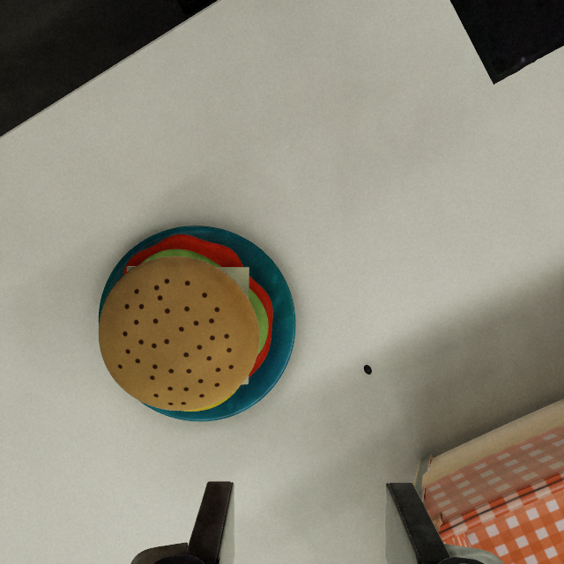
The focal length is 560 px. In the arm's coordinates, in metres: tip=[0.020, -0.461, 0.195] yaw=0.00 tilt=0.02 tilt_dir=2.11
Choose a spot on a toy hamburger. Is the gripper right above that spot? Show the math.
Toy hamburger: pixel (182, 339)
Going straight down, the gripper lands at: (298, 379)
Gap right in the picture ≈ -0.048 m
Gap up in the picture ≈ 0.033 m
Picture right, in the arm's axes = (cos(yaw), sin(yaw)) = (cos(0.00), sin(0.00)) = (1.000, 0.000)
Picture up, in the arm's axes = (-sin(yaw), cos(yaw)) = (0.000, 1.000)
Move = gap right × picture right + gap up × picture up = -0.048 × (1.000, 0.000) + 0.033 × (0.000, 1.000) = (-0.048, 0.033) m
Goal = tip + move = (0.020, -0.461) + (-0.048, 0.033) = (-0.028, -0.428) m
Distance to move = √((-0.048)² + 0.033²) = 0.058 m
Lined up (within 0.02 m)? 0.058 ≥ 0.02, so no
